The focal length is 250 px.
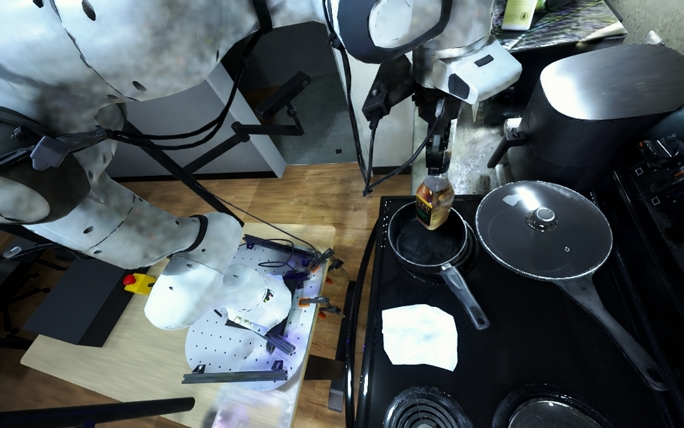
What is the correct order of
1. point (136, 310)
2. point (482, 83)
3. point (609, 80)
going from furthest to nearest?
point (136, 310) → point (609, 80) → point (482, 83)

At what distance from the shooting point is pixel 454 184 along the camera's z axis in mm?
866

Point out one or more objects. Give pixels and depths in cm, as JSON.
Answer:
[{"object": "glass lid", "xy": [556, 246], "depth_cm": 54.9}, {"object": "white napkin", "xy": [412, 340], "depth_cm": 60.2}, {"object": "brown syrup bottle", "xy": [437, 203], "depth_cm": 52.3}, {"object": "black saucepan", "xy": [430, 252], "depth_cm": 69.4}, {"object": "frying pan", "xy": [629, 348], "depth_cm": 42.7}]

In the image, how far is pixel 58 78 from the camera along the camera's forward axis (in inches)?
8.16

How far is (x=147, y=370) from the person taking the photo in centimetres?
84.5

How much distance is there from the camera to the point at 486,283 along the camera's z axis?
2.058ft

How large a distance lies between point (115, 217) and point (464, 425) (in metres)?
0.728

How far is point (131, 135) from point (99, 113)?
0.080 m

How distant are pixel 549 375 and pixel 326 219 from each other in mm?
1630

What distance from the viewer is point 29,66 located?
0.198 metres

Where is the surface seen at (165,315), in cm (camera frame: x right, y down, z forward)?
(-32.0, 18.4, 45.2)

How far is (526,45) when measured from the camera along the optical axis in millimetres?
730

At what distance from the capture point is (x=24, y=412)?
1.427 feet

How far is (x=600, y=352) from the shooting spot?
50.5 centimetres

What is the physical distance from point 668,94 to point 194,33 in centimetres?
84.0

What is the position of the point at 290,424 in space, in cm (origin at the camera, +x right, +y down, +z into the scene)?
(-13.8, 55.8, 66.1)

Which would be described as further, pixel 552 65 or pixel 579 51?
pixel 579 51

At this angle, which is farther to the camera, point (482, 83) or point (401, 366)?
point (401, 366)
